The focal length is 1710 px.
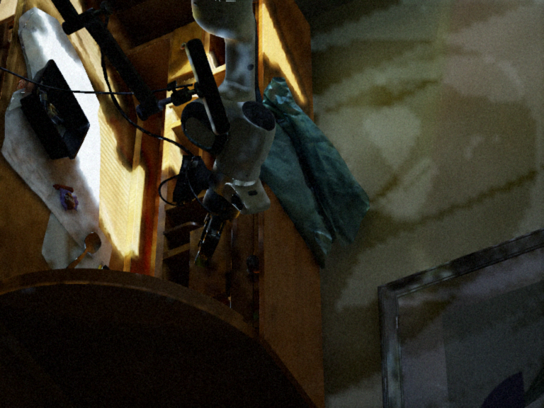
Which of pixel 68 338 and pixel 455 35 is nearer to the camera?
pixel 68 338

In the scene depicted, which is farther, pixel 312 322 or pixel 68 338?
pixel 312 322

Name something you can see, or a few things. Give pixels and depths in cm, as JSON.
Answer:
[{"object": "spoon", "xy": [91, 239], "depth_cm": 358.0}, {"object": "dark green cloth", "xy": [295, 171], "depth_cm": 353.7}, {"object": "white paper", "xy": [59, 248], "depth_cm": 344.5}, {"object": "purple packet", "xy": [73, 203], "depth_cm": 354.3}]

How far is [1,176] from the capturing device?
10.909ft

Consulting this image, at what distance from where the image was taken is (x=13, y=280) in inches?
121.46

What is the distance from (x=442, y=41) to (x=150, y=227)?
0.802 m

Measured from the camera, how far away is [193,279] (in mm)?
3348

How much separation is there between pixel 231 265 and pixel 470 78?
33.60 inches

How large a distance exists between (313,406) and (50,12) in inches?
45.68

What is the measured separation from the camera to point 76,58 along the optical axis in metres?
3.852

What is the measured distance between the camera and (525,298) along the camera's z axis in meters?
3.262

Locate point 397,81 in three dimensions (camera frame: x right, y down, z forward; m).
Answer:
(0.290, -0.284, 3.954)

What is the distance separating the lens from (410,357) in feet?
10.828

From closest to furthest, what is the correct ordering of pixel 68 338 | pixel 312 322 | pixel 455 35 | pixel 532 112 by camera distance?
pixel 68 338 < pixel 312 322 < pixel 532 112 < pixel 455 35

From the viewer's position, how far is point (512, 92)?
12.245 ft

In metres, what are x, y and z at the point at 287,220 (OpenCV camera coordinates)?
(0.032, 0.034, 3.489)

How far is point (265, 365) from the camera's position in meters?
3.204

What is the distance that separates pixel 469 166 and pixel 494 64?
1.032 feet
